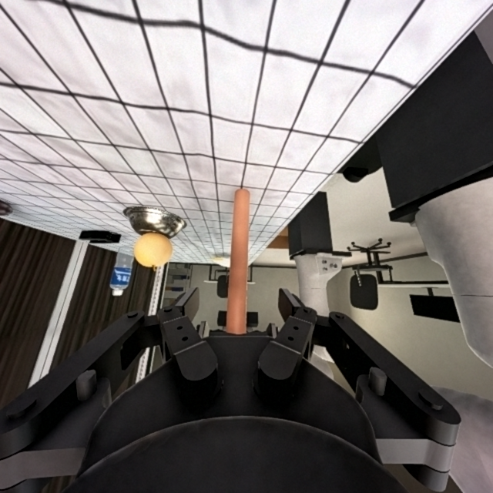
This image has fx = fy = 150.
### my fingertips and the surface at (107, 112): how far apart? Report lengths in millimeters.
~209 millimeters

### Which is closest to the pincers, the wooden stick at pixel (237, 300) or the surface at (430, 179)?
the wooden stick at pixel (237, 300)

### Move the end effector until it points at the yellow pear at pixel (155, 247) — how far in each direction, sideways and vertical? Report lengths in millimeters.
left by 175 millimeters, up by 26 millimeters

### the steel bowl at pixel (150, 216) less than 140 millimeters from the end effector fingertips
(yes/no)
no

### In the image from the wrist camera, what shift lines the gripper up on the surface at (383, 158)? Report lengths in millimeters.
right by 294 millimeters, up by 208 millimeters

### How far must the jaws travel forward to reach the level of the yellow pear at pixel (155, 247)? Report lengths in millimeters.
~178 millimeters

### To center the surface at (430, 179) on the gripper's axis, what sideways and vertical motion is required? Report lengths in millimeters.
right by 295 millimeters, up by 140 millimeters

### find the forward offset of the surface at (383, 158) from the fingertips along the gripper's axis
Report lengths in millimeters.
~179 millimeters

